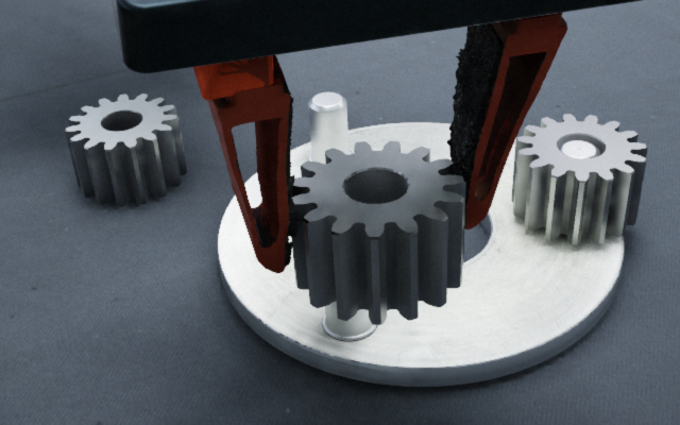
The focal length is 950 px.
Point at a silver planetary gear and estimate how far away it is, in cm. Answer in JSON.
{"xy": [351, 206], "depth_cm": 21.7}
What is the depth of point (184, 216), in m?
0.350
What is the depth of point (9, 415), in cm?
27.4
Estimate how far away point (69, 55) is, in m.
0.463
